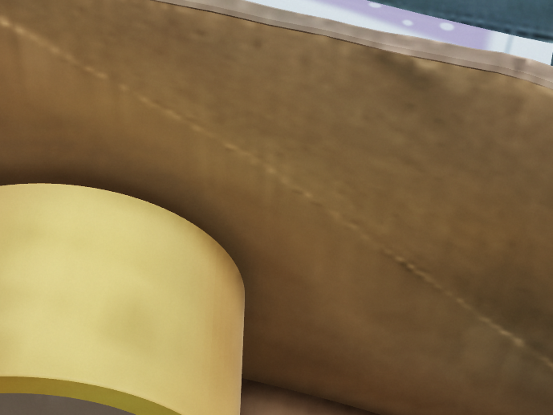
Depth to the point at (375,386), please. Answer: 37.4 centimeters
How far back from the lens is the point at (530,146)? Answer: 27.9 centimeters
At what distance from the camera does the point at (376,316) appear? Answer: 34.8 centimeters
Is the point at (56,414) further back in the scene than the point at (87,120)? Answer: Yes
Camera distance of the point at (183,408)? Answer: 29.7 centimeters
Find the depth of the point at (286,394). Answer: 38.7 centimeters
